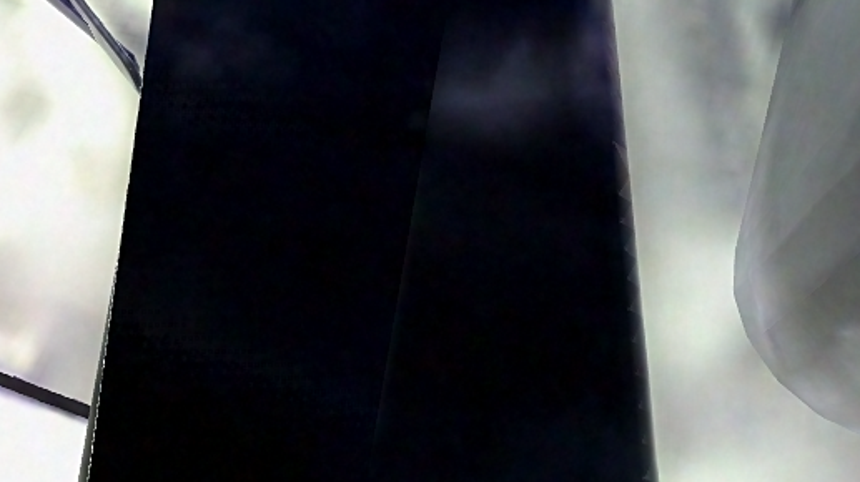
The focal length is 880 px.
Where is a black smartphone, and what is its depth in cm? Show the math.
Position in the image: (406, 418)
Edges: (113, 278), (641, 310)
Size in the image = sqrt((641 - 113)^2 + (310 - 278)^2) = 529 px
Physical size: about 8.4 cm
Distance from the camera = focal length * physical size / size in the image = 880 * 8.4 / 529 = 14.0 cm
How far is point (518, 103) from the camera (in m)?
0.153
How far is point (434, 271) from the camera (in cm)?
14.2
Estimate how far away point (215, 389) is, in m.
0.138
